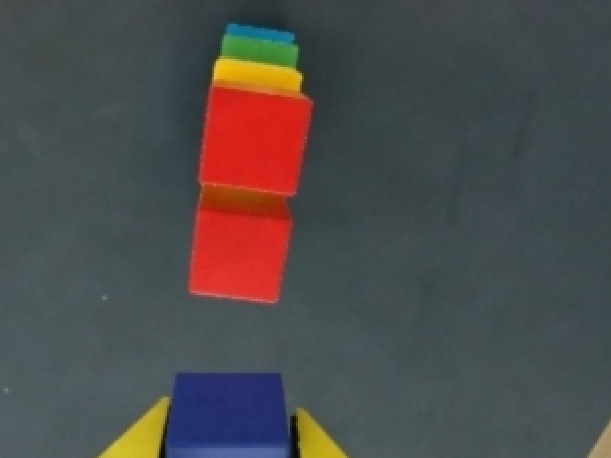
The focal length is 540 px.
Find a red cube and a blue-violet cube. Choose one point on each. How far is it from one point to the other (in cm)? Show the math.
Red cube: at (259, 120), depth ≈ 15.0 cm
Blue-violet cube: at (216, 422), depth ≈ 13.1 cm
Gap across the image ≈ 8.4 cm
Depth gap = 15.0 - 13.1 = 1.9 cm
Straight-line distance = sqrt(gap across the image^2 + depth gap^2) = sqrt(8.4^2 + 1.9^2) = 8.6 cm
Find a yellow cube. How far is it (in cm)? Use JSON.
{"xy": [263, 71], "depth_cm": 17.0}
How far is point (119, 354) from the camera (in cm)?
33.5
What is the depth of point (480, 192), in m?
0.280
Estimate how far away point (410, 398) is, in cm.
35.2
